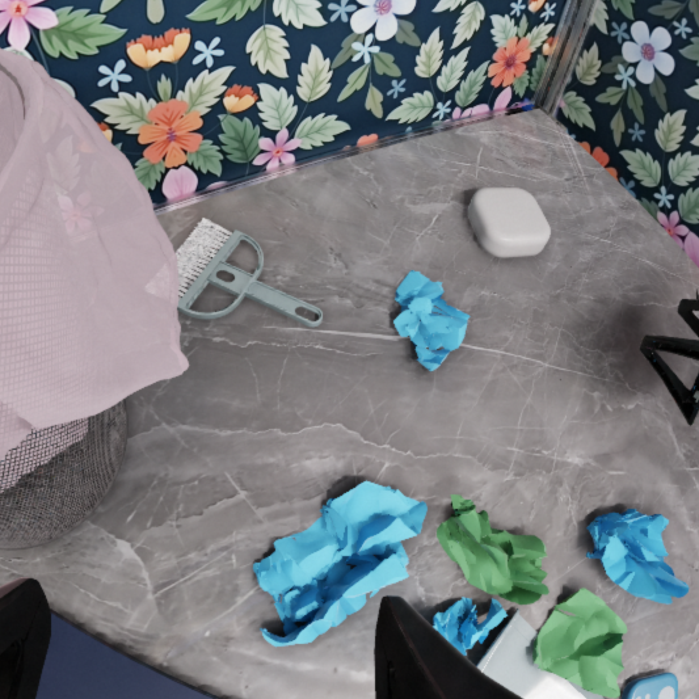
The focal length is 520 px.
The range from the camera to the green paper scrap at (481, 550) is 38 centimeters.
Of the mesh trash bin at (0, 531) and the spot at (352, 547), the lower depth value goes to the mesh trash bin at (0, 531).
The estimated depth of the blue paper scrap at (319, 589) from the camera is 36 centimeters.
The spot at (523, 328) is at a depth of 50 centimeters.
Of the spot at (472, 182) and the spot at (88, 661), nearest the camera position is the spot at (88, 661).
